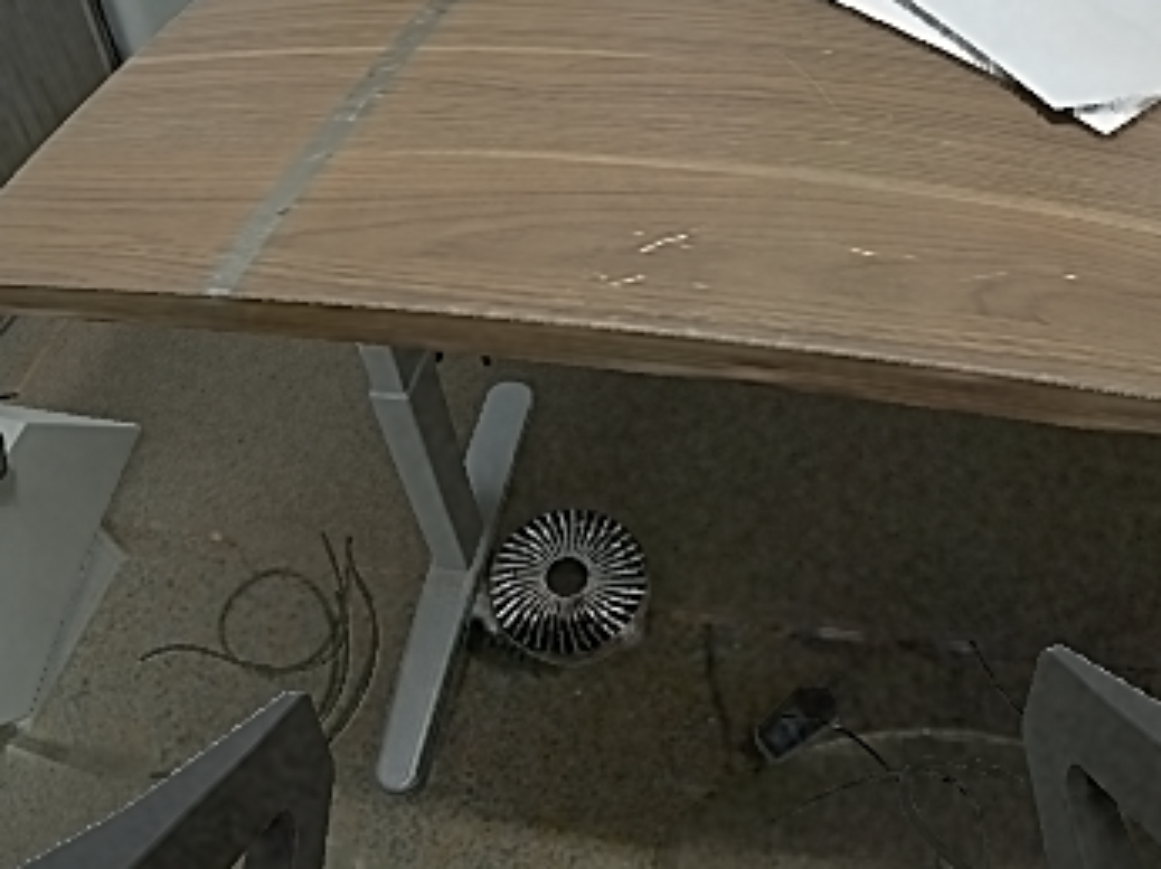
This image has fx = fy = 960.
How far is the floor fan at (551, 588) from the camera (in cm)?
123.6
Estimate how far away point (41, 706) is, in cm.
113.9
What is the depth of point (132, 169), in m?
0.446
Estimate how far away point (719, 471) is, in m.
1.414
